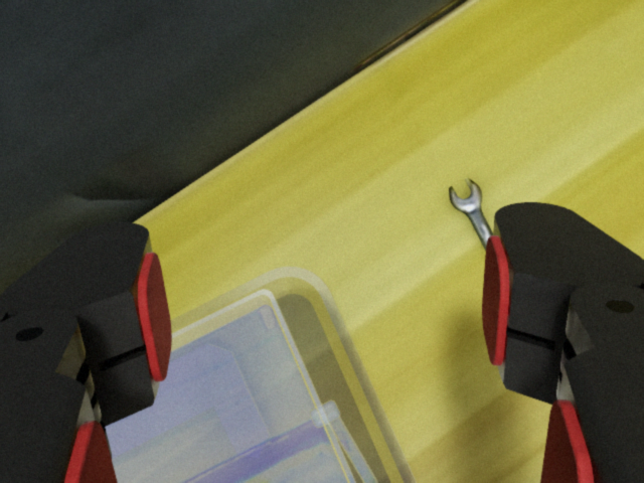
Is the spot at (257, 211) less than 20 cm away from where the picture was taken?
no
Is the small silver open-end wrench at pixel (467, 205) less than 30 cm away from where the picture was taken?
no
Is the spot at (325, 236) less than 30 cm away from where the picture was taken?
no
